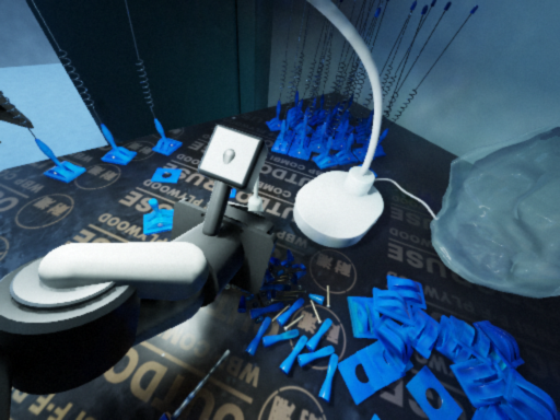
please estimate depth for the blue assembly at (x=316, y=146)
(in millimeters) 458
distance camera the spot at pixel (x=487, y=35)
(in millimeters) 418
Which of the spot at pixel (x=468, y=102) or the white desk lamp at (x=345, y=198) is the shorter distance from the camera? white desk lamp at (x=345, y=198)
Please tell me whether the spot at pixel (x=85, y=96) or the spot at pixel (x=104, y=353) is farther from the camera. spot at pixel (x=85, y=96)
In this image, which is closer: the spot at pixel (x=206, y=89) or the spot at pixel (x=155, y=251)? spot at pixel (x=155, y=251)
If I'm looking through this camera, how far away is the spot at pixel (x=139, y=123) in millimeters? 847
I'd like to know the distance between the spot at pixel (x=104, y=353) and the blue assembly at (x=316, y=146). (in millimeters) 440
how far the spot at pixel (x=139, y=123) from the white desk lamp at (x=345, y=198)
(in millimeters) 890
